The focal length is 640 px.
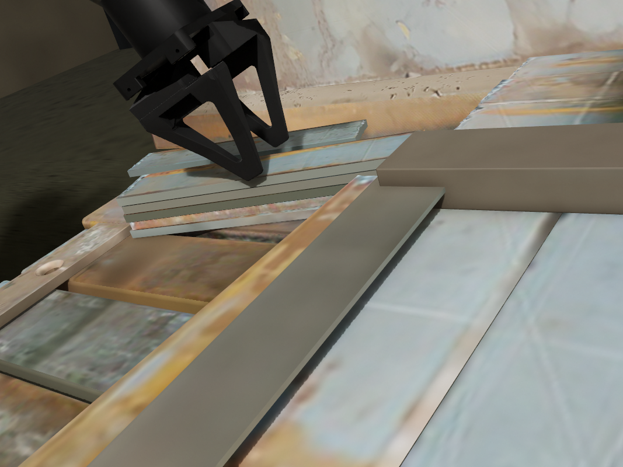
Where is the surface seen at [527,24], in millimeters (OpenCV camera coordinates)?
(189, -183, 556)

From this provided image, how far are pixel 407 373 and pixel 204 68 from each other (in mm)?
716

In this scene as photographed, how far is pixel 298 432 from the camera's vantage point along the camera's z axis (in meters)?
0.13

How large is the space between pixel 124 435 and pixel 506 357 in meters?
0.08

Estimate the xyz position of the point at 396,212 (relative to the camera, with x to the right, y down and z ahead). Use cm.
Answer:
(2.5, -0.6, 18.7)

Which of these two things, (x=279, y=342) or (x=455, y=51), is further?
(x=455, y=51)

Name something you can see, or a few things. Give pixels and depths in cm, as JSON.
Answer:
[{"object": "light blue bar", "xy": [219, 181], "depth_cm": 46.0}, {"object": "flat brown bar", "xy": [69, 257], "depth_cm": 48.4}]

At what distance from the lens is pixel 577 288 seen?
14.6 centimetres

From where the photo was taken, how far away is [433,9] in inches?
23.46

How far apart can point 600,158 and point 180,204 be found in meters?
0.35

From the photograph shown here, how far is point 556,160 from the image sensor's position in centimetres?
17.5

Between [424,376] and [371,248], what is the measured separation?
0.05m

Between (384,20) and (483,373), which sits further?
(384,20)

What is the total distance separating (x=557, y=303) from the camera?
0.470 feet

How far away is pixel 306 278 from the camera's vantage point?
0.17 metres

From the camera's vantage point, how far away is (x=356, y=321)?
0.520ft

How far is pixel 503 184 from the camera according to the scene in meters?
0.18
